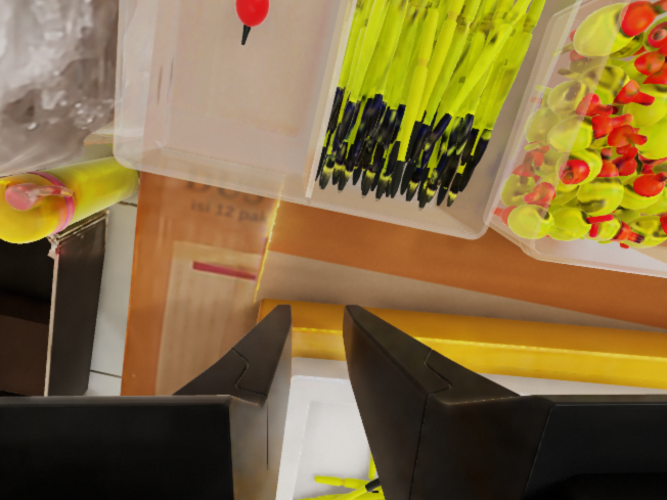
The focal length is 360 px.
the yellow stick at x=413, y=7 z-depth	11.8 cm
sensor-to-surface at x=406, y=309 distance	18.6 cm
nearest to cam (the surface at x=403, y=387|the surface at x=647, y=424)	The surface at x=647, y=424
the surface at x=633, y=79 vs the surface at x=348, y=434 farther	The surface at x=348, y=434
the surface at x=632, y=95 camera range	13.7 cm
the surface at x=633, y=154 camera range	15.0 cm
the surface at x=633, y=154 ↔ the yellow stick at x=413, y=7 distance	10.1 cm
